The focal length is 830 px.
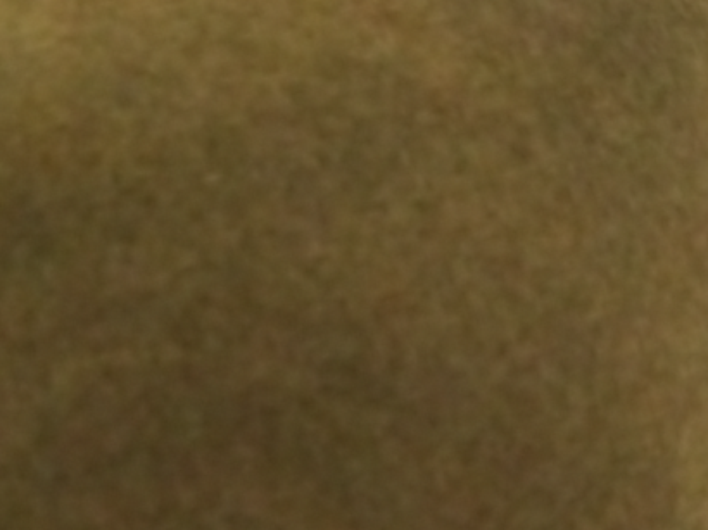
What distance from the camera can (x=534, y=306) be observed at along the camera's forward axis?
246mm

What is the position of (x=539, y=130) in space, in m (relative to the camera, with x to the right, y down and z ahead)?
(0.060, -0.043, 0.261)

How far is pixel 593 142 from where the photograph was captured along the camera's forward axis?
264 millimetres

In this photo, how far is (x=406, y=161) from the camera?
247mm

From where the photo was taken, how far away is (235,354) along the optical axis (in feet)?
0.730

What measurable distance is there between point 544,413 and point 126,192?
13.7cm

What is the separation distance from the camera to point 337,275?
23.4 cm

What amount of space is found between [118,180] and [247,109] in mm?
44

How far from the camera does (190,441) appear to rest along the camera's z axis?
0.704ft

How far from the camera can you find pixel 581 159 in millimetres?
262

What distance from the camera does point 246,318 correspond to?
0.225 meters

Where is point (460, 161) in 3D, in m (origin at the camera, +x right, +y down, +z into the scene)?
(0.033, -0.031, 0.251)

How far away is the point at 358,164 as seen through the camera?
24.3 centimetres

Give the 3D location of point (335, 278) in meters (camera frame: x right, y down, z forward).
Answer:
(-0.005, 0.004, 0.234)

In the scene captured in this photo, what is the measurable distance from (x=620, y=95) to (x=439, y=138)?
7.1cm
